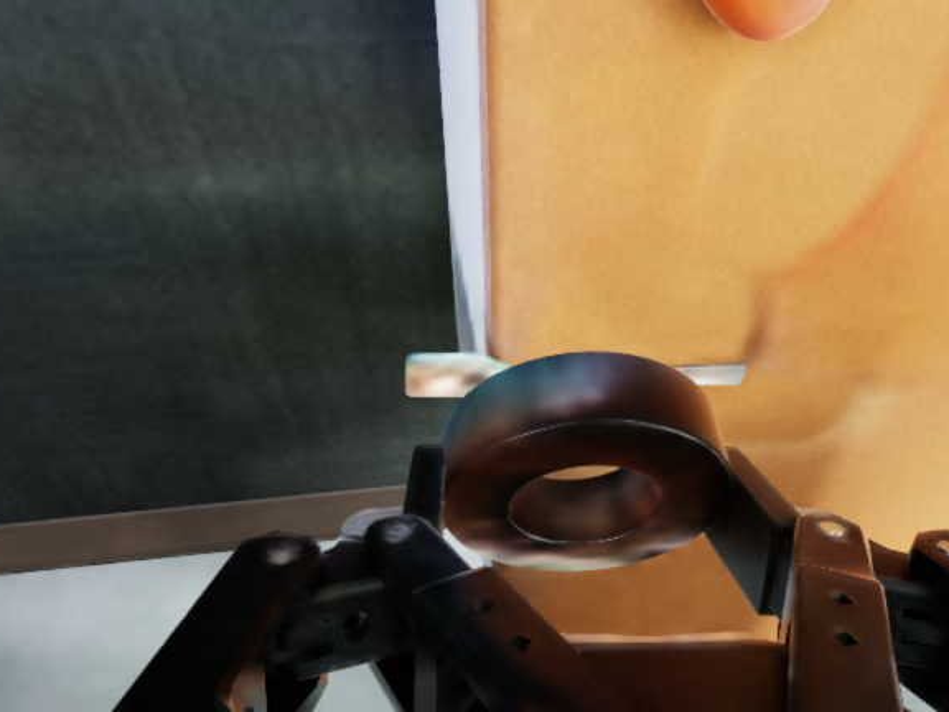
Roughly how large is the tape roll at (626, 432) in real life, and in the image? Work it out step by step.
Real size ~ 5.9 cm
Edges: (445, 464), (728, 458)
Apparent size = sqrt((728 - 445)**2 + (464 - 458)**2) = 283 px
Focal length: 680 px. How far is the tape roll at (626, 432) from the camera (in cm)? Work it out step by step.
Depth = focal length * real size / apparent size = 680 * 5.9 / 283 = 14.2 cm
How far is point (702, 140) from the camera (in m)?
0.226
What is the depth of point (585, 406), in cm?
13.2
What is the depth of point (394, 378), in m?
1.034
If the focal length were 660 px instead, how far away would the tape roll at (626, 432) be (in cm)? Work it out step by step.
Depth = focal length * real size / apparent size = 660 * 5.9 / 283 = 13.8 cm
